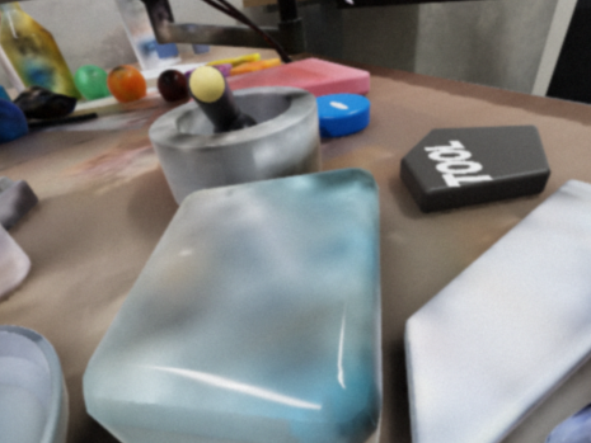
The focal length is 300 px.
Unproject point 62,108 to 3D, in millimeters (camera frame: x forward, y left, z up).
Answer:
(418, 357, 176)

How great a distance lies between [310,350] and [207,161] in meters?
0.11

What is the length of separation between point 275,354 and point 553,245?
11.6 cm

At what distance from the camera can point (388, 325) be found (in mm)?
117

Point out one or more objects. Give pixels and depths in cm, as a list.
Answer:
- pale teal container [212,334]: 7.4 cm
- white packet [460,343]: 9.6 cm
- dark grey pentagonal block [475,166]: 16.2 cm

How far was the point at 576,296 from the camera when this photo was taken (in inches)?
4.10

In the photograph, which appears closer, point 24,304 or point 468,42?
point 24,304

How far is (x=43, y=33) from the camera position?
0.43 metres

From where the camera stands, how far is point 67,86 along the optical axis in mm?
480

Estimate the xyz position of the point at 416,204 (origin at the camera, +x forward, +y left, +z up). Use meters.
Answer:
(0.168, -0.064, 0.011)

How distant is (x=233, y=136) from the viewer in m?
0.15

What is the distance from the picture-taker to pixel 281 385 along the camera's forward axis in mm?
65

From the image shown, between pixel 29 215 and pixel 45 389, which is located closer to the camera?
pixel 45 389

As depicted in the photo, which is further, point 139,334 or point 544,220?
point 544,220

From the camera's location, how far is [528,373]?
0.291 ft

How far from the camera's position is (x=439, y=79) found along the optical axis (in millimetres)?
339

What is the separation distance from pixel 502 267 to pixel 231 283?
0.10 metres

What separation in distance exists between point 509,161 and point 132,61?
1.06m
